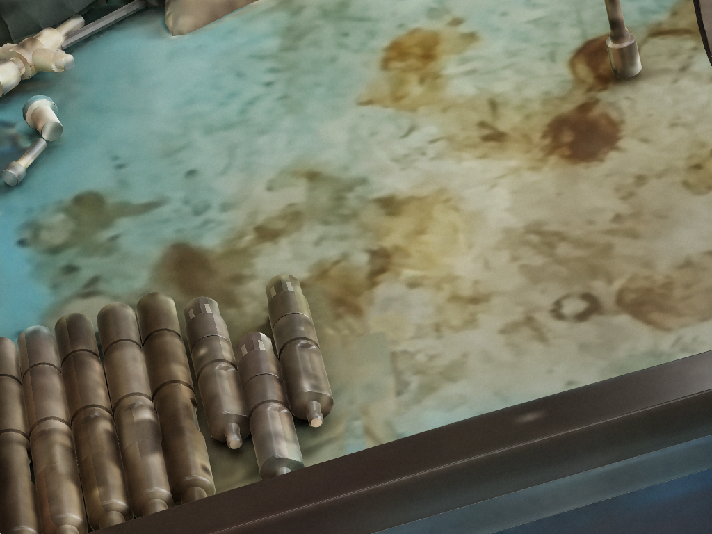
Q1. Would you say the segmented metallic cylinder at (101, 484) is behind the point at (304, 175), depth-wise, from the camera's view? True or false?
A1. False.

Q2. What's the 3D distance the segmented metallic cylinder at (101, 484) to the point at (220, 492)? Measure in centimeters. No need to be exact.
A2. The real-world distance between the segmented metallic cylinder at (101, 484) and the point at (220, 492) is approximately 5 cm.

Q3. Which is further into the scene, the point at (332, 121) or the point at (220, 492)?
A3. Between the point at (332, 121) and the point at (220, 492), the more distant from the lens is the point at (332, 121).

